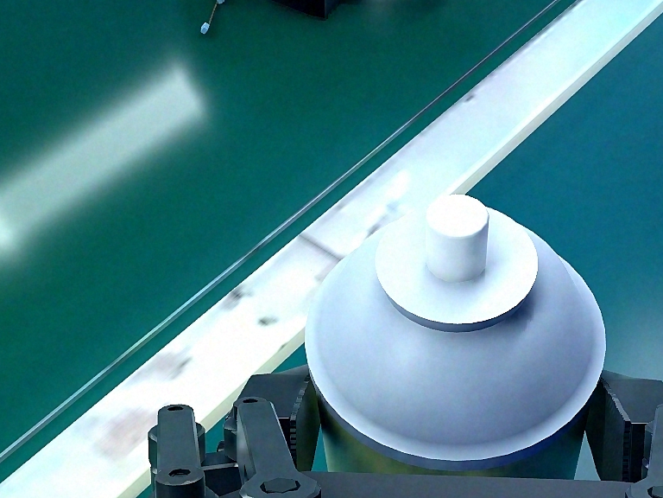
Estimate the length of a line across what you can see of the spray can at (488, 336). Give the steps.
True size ≈ 6.3 cm
Edges: (304, 330), (605, 340)
Apparent size = sqrt((605 - 304)^2 + (340 - 330)^2) = 301 px
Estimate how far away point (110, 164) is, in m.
0.54
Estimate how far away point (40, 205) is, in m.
0.52
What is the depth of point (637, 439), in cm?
17.8
